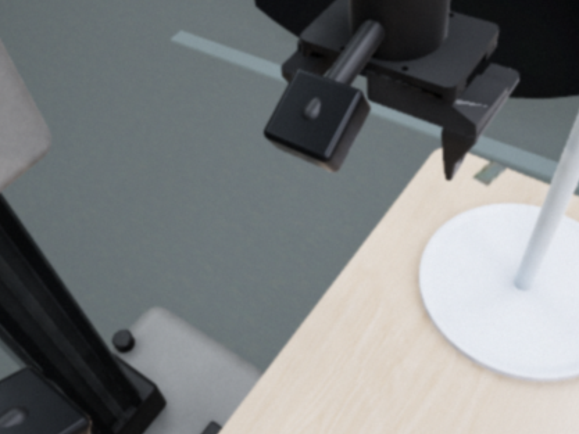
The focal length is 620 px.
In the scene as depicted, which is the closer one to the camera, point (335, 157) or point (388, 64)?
point (335, 157)

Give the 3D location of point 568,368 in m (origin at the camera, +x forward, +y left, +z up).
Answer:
(0.586, -0.262, -0.142)

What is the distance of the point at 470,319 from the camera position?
0.63 m

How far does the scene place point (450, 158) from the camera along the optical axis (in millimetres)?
384

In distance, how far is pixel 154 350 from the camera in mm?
1252

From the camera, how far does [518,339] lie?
2.002 ft

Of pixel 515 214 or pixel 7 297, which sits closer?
pixel 515 214

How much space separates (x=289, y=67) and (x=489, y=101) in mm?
128

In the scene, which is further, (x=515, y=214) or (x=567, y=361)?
(x=515, y=214)

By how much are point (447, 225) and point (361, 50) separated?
0.41 m

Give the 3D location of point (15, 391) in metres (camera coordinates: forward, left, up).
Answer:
(0.248, 0.109, -0.070)

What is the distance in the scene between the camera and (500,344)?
0.61m

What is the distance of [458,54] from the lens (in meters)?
0.35

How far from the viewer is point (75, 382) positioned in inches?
36.77

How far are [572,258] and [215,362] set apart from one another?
2.479 feet

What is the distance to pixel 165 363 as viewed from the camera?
1230 mm

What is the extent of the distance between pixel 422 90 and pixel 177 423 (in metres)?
0.97
